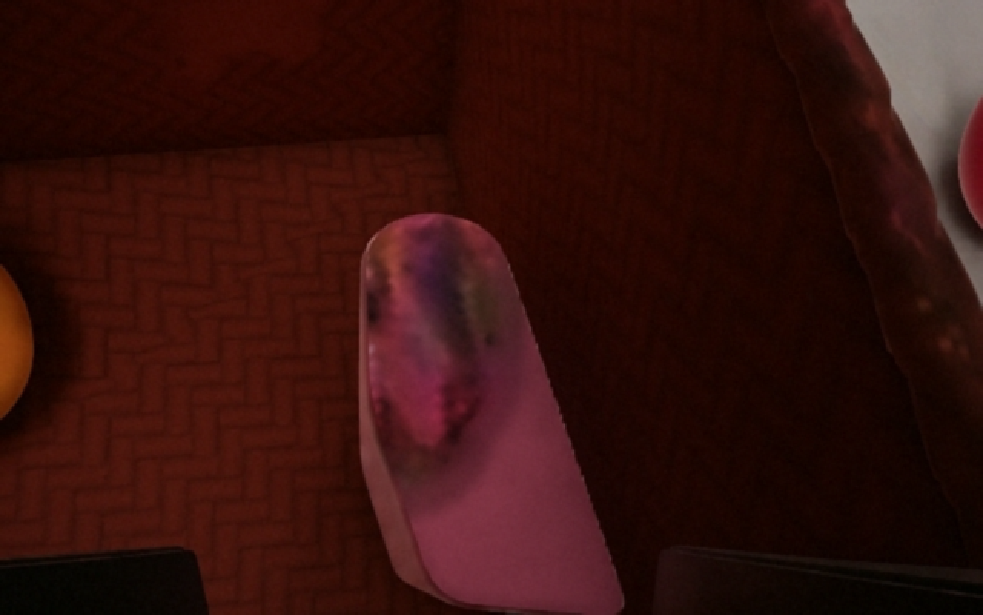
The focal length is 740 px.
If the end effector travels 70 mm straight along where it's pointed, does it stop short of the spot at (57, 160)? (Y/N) Y
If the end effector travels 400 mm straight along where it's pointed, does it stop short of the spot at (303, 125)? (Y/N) N
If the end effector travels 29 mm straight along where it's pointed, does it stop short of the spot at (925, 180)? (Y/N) N
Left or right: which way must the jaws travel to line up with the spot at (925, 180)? right
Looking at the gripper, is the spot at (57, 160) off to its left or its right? left
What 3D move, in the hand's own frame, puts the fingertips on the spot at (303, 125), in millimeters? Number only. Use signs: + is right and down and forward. [-55, -17, 181]
